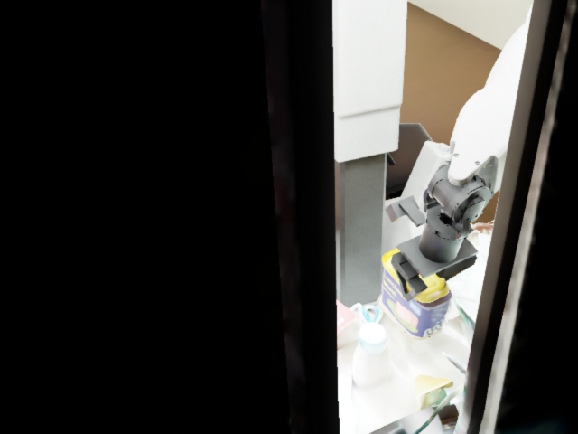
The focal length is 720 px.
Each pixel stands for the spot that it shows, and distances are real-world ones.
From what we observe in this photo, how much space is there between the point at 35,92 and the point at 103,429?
31.9 cm

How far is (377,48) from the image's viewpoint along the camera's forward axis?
1514 mm

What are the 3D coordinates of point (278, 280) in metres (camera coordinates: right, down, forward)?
(-0.009, 0.056, 0.629)

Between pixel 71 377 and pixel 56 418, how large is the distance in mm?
44

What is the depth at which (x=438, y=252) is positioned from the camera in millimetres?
1018

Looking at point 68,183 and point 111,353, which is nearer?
point 68,183

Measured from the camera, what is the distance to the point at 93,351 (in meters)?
0.58

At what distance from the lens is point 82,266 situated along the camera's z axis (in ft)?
1.74

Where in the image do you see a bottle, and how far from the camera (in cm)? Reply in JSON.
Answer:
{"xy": [371, 368], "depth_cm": 110.8}

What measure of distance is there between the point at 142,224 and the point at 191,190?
44 millimetres

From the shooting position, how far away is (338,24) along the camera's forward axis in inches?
57.52

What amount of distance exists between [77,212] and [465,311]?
30.58 inches

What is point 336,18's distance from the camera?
4.783 ft

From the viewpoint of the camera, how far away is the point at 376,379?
1.13 m

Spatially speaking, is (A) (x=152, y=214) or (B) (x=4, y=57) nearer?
(B) (x=4, y=57)

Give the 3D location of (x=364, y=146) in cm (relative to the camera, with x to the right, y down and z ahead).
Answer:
(17.4, -16.2, 165.8)

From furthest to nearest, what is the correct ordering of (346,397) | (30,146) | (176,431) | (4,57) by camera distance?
(346,397) > (176,431) > (30,146) > (4,57)

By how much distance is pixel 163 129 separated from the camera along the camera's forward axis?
0.50m
